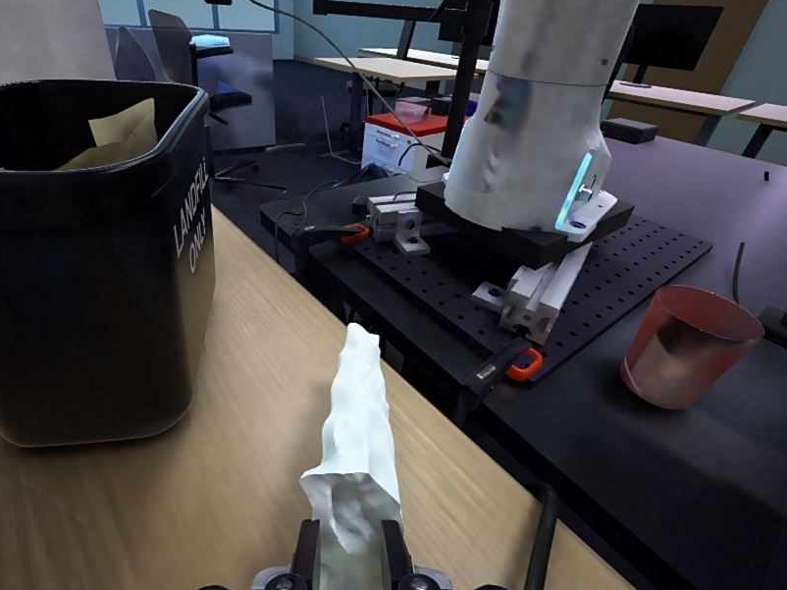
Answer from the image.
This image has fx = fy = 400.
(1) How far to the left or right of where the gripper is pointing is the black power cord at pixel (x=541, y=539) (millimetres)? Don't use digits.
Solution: Eighty-seven millimetres to the right.
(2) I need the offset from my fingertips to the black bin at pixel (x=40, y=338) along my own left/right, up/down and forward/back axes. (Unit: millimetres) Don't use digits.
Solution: One hundred thirty-five millimetres to the left, then seventy-nine millimetres up, then ten millimetres forward.
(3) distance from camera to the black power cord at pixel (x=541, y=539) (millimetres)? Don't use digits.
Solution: One hundred eighty-two millimetres.
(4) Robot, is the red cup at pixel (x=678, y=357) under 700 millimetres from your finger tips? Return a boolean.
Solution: True
